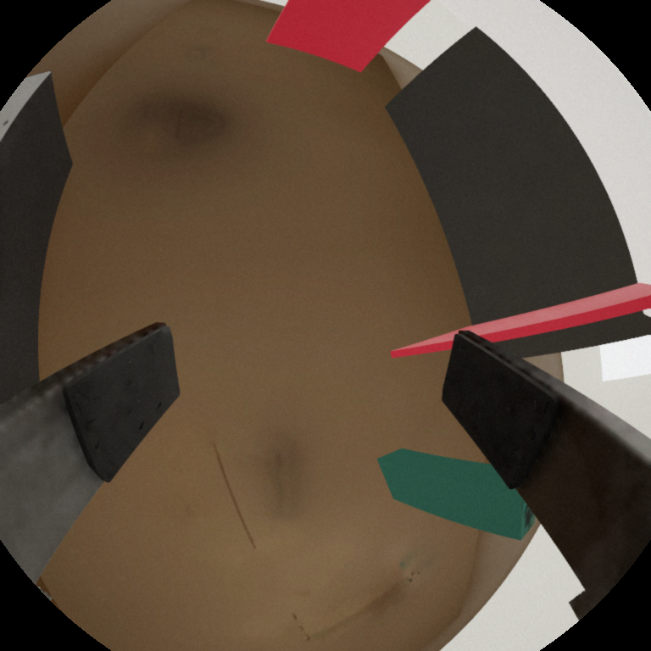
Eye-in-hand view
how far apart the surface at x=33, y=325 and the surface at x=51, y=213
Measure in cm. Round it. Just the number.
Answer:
23
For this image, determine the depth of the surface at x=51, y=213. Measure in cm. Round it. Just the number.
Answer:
30
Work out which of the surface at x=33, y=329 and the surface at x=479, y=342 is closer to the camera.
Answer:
surface at x=479, y=342
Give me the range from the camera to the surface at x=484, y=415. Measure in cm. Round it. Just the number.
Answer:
6
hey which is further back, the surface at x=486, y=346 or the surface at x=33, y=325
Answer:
surface at x=33, y=325
